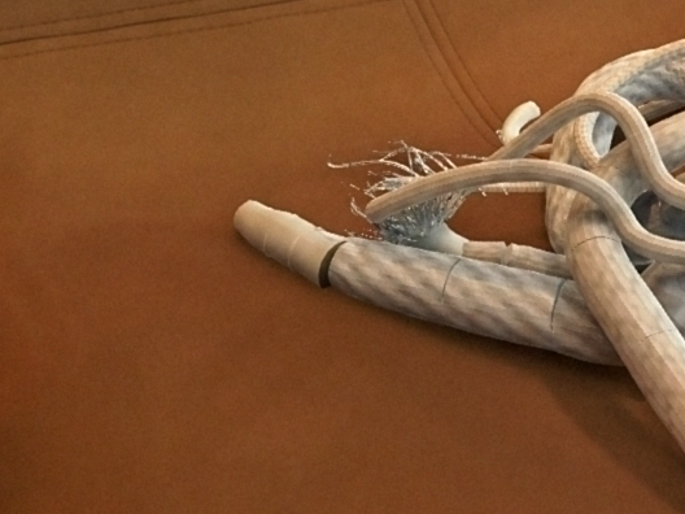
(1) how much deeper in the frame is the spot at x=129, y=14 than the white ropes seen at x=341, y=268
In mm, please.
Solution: 88 mm
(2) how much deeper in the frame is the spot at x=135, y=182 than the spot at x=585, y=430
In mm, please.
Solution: 103 mm
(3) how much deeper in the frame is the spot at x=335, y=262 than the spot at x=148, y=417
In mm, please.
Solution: 56 mm
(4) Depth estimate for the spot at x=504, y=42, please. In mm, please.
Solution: 407 mm
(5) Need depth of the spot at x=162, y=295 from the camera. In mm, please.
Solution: 270 mm
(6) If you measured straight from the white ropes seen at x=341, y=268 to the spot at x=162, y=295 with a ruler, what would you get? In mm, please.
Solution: 50 mm
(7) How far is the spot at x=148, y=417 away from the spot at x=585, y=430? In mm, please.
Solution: 98 mm
